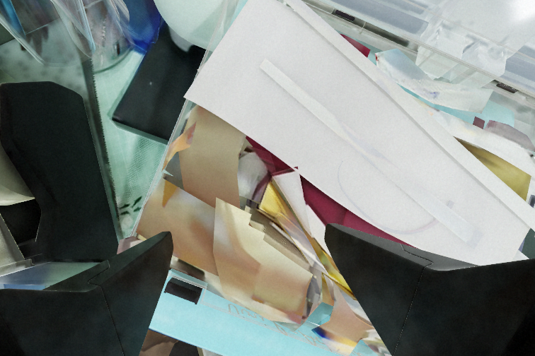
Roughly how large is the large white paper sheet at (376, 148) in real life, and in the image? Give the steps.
Real span ~ 29.6 cm
Endpoints: (220, 41), (520, 246)
Span in pixels = sqrt((520 - 220)**2 + (246 - 41)**2) = 363 px
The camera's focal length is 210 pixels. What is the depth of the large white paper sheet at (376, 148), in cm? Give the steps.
Depth = focal length * real span / span in pixels = 210 * 29.6 / 363 = 17.1 cm
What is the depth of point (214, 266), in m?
0.173
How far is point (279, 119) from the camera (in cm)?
16.7
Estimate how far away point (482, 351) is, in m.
0.048
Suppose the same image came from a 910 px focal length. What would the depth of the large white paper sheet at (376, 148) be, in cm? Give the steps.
Depth = focal length * real span / span in pixels = 910 * 29.6 / 363 = 74.2 cm
